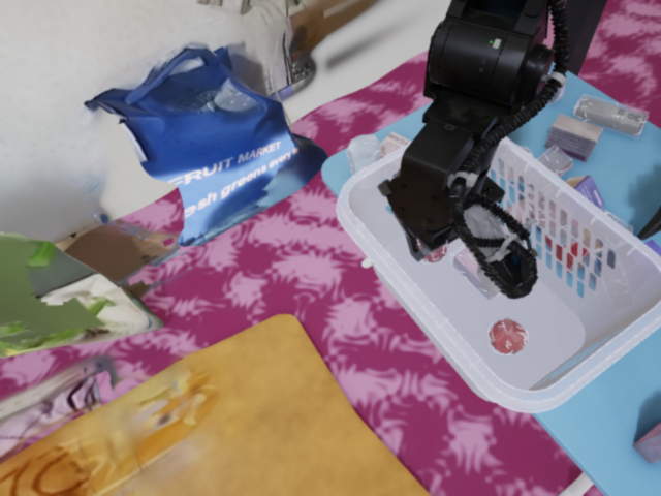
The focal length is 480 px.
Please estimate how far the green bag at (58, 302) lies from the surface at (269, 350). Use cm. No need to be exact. 32 cm
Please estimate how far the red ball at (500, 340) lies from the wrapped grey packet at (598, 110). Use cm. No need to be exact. 39 cm
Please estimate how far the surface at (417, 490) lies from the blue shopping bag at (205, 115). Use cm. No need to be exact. 68 cm
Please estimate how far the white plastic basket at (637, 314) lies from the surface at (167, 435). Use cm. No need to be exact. 64 cm
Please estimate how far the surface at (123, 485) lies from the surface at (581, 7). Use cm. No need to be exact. 100 cm
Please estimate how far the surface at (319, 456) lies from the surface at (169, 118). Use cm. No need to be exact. 59 cm
